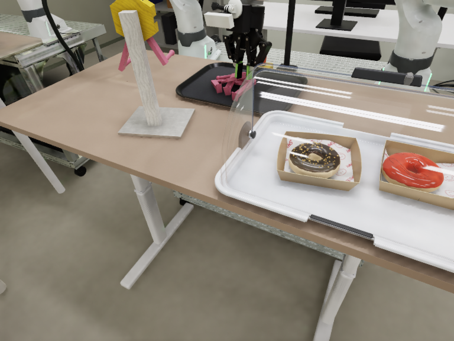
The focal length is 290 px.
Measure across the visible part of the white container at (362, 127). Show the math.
Physical span ≈ 24.3 cm
Opposite edges: (329, 226), (382, 70)
Span in the image = √((382 - 329)² + (226 - 70)²) = 165 px
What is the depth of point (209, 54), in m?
1.287
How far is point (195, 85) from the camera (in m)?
0.878
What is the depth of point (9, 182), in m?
1.960
